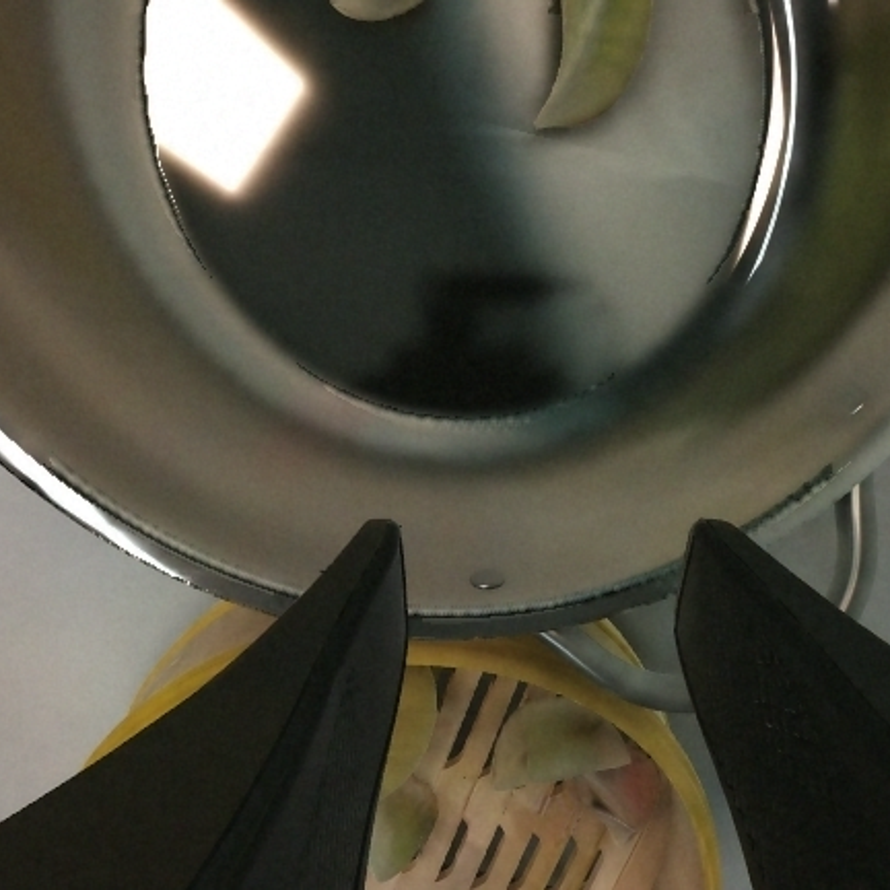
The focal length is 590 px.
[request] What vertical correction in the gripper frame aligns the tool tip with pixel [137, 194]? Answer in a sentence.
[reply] The gripper should go 4.6 cm up.
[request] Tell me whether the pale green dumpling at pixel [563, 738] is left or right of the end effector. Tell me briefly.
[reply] My answer: right.
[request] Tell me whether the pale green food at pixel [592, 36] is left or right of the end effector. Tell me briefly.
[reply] My answer: right.
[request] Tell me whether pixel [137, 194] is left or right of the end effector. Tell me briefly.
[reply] My answer: left.
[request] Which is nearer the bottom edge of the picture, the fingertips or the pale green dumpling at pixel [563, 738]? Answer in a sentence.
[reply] The pale green dumpling at pixel [563, 738] is closer to the bottom edge than the fingertips.
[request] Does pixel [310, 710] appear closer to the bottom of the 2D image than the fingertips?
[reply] Yes.
